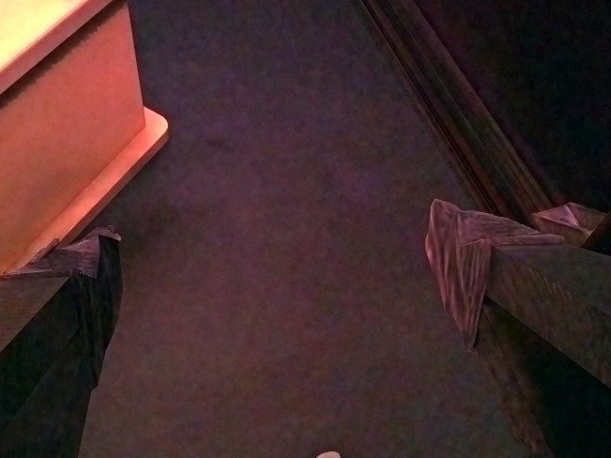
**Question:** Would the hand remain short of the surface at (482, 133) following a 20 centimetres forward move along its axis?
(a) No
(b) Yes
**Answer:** a

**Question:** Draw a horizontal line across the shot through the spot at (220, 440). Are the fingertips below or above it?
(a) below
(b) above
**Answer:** b

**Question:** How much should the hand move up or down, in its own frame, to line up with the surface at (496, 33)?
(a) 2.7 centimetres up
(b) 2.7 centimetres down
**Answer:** b

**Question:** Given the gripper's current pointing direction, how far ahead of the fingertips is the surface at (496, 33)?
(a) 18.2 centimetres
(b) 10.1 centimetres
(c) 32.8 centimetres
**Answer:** a

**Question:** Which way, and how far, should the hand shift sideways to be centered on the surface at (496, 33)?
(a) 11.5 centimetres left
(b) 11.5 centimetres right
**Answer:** b

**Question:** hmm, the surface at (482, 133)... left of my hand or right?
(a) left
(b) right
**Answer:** b

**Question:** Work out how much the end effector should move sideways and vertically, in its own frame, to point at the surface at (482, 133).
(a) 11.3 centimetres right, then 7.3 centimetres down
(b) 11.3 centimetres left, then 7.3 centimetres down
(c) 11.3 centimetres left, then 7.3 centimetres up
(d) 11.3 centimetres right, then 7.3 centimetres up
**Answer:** a

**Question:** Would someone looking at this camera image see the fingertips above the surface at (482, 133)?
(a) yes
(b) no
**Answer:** b

